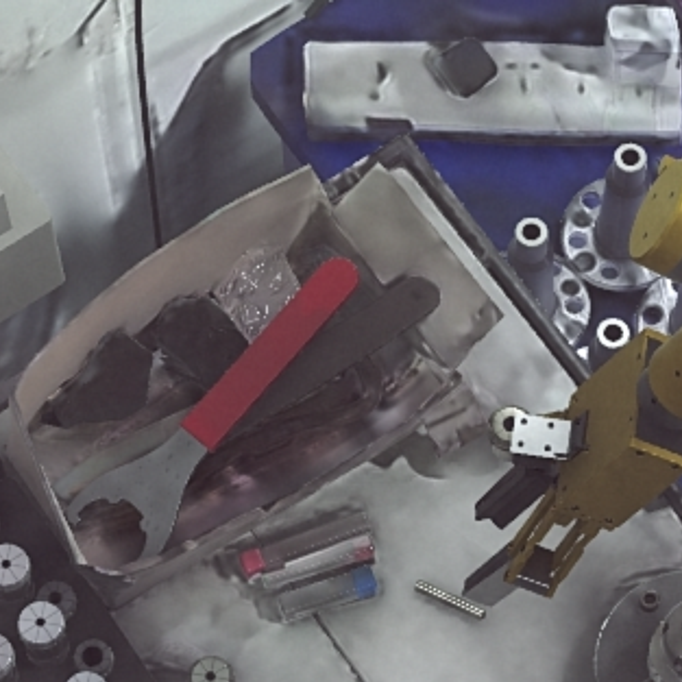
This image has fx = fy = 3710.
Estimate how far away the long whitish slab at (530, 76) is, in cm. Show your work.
True span ≈ 29.7 cm
Opposite edges: (302, 76), (681, 76)
Span in the image = 681 - 302 = 379 px
Depth = focal length * true span / span in the image = 3710 * 29.7 / 379 = 290.7 cm
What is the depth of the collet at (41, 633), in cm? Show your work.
True span ≈ 3.7 cm
Opposite edges: (41, 601), (41, 657)
Span in the image = 657 - 601 = 56 px
Depth = focal length * true span / span in the image = 3710 * 3.7 / 56 = 245.1 cm
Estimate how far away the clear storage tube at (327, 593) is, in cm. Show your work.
True span ≈ 6.5 cm
Opposite edges: (280, 609), (374, 578)
Span in the image = sqrt((374 - 280)^2 + (609 - 578)^2) = 99 px
Depth = focal length * true span / span in the image = 3710 * 6.5 / 99 = 243.6 cm
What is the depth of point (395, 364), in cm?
249.4
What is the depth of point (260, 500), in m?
2.456
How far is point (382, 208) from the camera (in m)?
2.475
